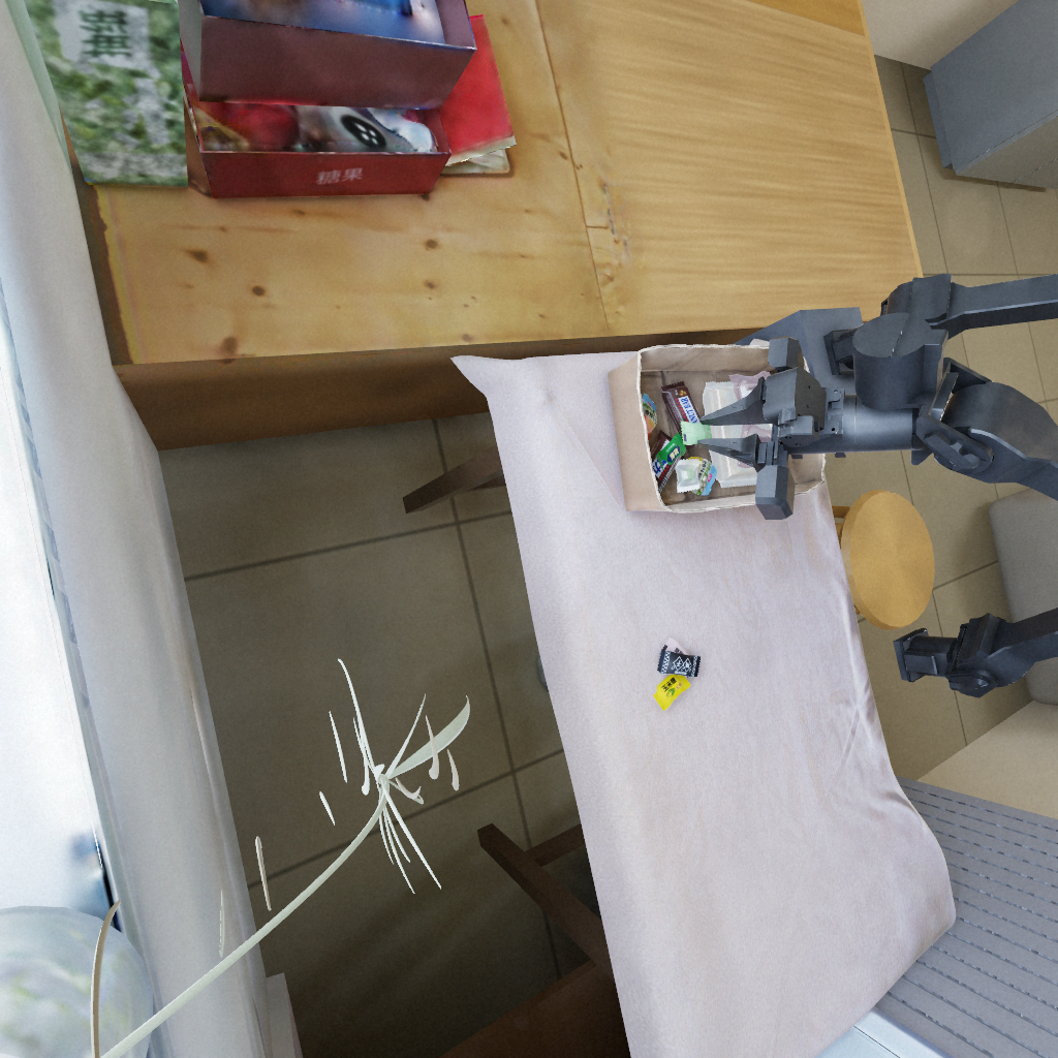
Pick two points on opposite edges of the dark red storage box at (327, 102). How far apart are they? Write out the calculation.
Real span ≈ 19.3 cm
Endpoints: (327, 30), (327, 196)
Span in pixels = 196 - 30 = 166 px
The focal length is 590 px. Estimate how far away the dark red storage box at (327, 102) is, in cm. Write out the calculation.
Depth = focal length · real span / span in pixels = 590 · 19.3 / 166 = 68.6 cm
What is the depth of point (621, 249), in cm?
103.6
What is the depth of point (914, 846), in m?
0.83
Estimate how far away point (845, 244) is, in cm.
132.7
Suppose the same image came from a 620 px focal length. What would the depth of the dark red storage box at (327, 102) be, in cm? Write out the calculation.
Depth = focal length · real span / span in pixels = 620 · 19.3 / 166 = 72.1 cm
